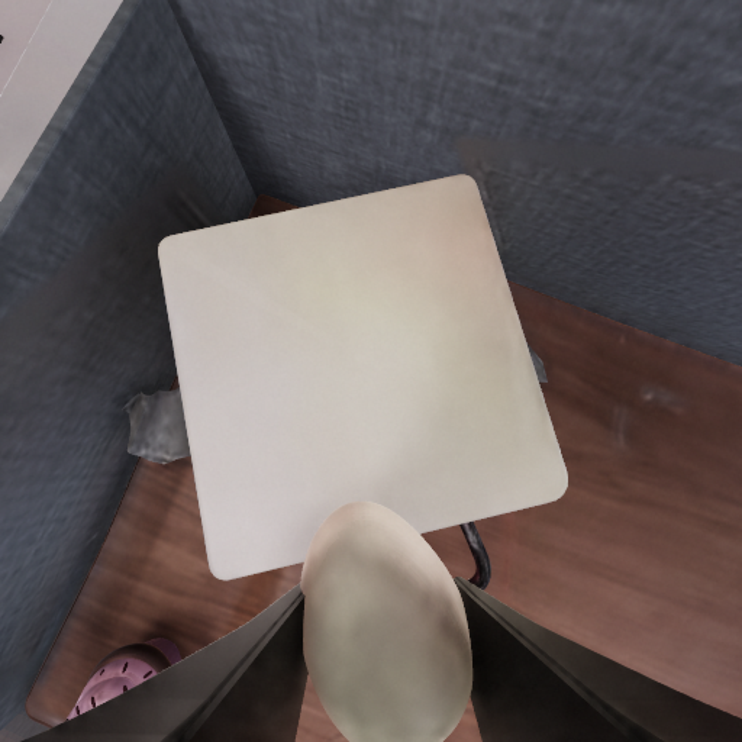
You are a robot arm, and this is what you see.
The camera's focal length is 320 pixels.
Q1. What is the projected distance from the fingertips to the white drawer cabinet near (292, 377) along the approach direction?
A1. approx. 2.3 in

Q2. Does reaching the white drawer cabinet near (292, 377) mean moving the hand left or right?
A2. left

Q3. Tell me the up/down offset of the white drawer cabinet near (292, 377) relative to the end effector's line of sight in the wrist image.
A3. up by 1.7 in

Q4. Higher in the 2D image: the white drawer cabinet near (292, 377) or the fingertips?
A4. the white drawer cabinet near (292, 377)

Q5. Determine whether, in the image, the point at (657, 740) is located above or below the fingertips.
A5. below

